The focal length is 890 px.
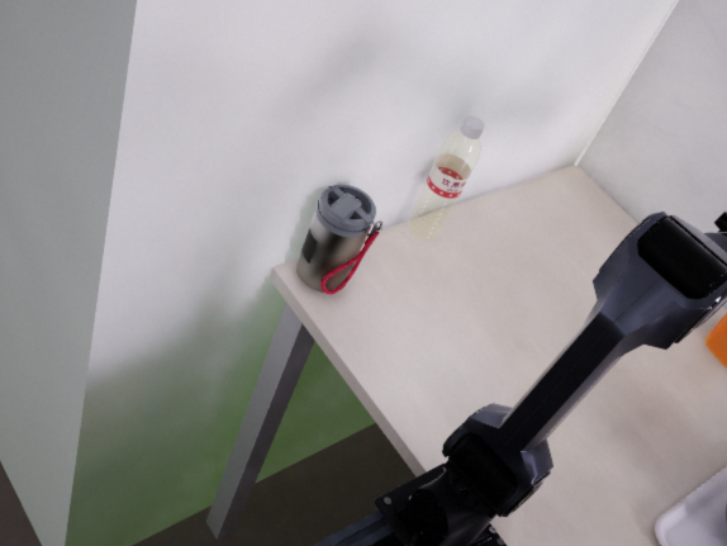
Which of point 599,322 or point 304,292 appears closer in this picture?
point 599,322

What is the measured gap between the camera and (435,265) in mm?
1356

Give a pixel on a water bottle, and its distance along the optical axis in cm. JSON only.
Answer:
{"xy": [432, 199], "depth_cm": 132.2}

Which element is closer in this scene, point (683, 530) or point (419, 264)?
point (683, 530)

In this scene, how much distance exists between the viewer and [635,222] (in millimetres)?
1590

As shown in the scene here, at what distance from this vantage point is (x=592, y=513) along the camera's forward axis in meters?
1.131

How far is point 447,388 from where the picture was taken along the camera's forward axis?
119.9 cm

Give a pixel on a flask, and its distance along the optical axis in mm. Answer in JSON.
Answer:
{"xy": [328, 237], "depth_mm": 1173}

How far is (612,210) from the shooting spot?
1593 millimetres

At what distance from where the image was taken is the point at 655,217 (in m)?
0.786

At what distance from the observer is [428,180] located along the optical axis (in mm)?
1318

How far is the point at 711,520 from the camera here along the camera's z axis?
117.7cm

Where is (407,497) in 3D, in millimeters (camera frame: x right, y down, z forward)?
(51, 260, 1031)

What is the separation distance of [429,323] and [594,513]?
337 millimetres

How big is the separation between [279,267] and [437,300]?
23.8 centimetres

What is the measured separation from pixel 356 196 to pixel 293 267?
5.75 inches

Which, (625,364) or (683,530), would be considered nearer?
(683,530)

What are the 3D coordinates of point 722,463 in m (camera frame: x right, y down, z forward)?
(0.507, 0.268, 1.258)

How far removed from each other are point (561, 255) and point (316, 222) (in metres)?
0.483
